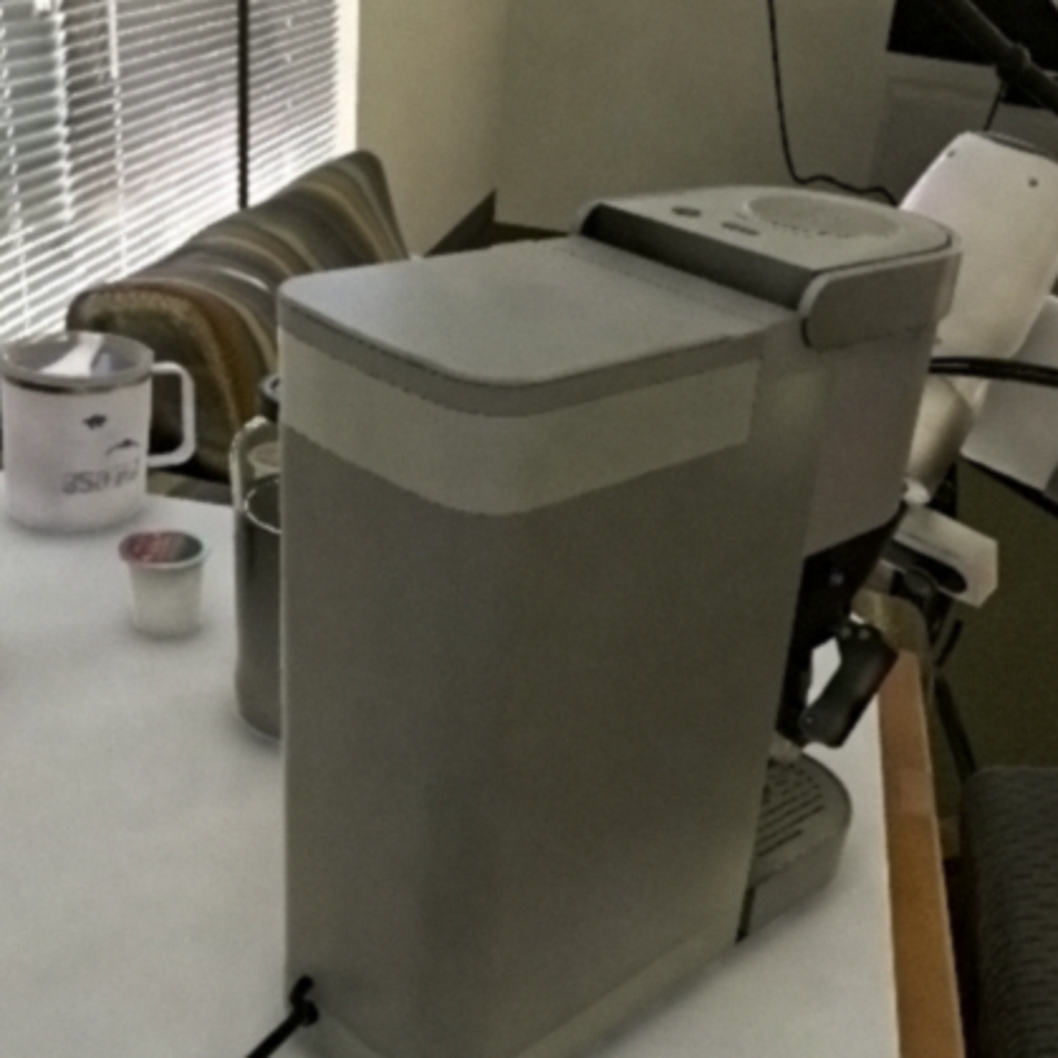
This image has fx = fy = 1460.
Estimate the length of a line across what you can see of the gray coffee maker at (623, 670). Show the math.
True span ≈ 32.1 cm
Opposite edges: (619, 197), (627, 1022)
Span in pixels = √((627 − 619)² + (1022 − 197)²) = 825 px
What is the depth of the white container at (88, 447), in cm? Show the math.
True span ≈ 12.2 cm
Opposite edges: (3, 450), (194, 444)
Span in pixels = √((194 − 3)² + (450 − 444)²) = 191 px
Distance from the camera = focal length × true span ÷ span in pixels = 1460 × 12.2 ÷ 191 = 93.3 cm
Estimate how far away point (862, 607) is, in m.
1.094
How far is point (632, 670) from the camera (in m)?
0.495
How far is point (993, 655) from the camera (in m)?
2.430
